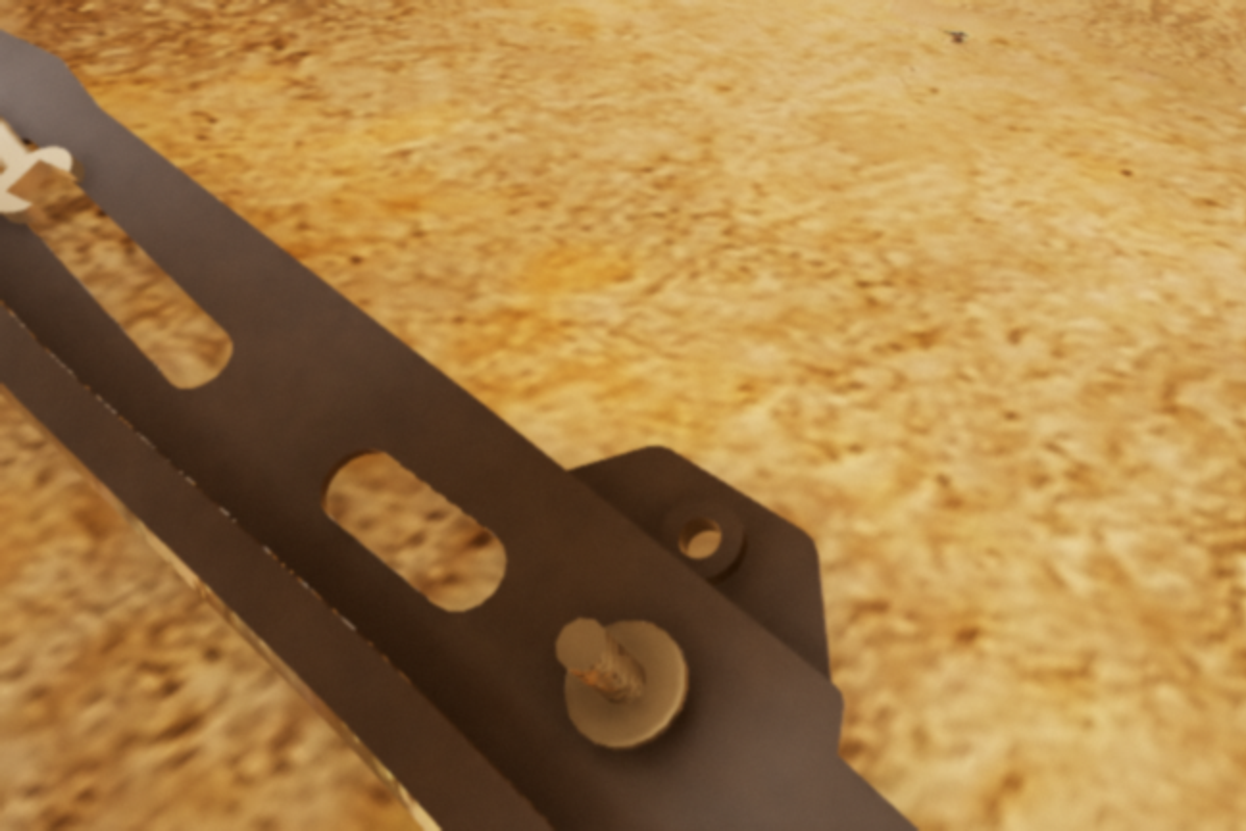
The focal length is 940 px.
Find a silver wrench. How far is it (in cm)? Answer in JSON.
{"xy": [25, 162], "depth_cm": 25.1}
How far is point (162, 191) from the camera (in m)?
0.240
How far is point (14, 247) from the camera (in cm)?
24.0
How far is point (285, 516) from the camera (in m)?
0.181
